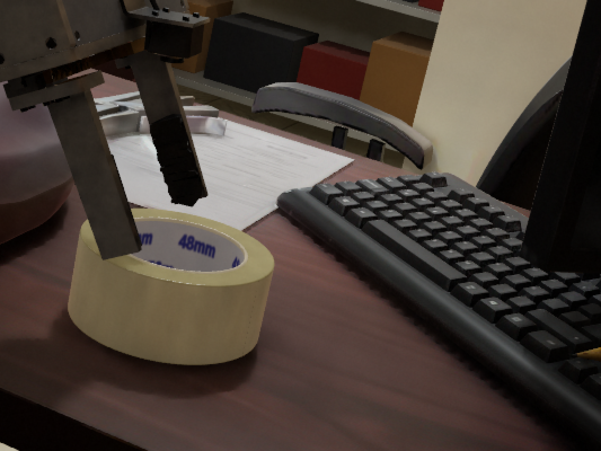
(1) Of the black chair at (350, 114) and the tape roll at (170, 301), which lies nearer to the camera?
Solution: the tape roll
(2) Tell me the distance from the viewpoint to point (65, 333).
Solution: approximately 657mm
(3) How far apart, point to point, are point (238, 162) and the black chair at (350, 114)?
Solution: approximately 729mm
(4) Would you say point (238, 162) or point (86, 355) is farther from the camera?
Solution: point (238, 162)
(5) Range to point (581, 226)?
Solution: approximately 730mm
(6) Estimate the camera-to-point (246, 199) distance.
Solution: approximately 931mm
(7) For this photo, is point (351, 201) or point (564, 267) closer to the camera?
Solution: point (564, 267)
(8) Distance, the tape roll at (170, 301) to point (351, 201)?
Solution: approximately 290mm
